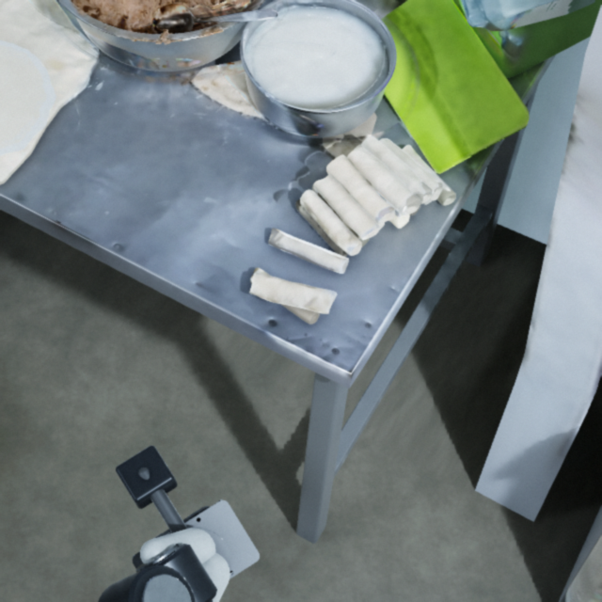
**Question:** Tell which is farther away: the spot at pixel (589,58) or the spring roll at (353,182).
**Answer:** Of the spot at pixel (589,58) and the spring roll at (353,182), the one with the larger depth is the spring roll at (353,182).

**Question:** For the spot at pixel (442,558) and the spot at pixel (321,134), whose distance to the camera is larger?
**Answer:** Of the two, the spot at pixel (442,558) and the spot at pixel (321,134), the farther is the spot at pixel (442,558).

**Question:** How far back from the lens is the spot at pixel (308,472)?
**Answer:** The camera's distance to the spot at pixel (308,472) comes out to 1.97 metres.

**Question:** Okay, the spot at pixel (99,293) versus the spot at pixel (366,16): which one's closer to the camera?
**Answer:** Looking at the spot at pixel (99,293) and the spot at pixel (366,16), the camera sits closer to the spot at pixel (366,16).

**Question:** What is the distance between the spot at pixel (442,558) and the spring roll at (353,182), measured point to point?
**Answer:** The segment joining the spot at pixel (442,558) and the spring roll at (353,182) has a length of 0.75 metres.

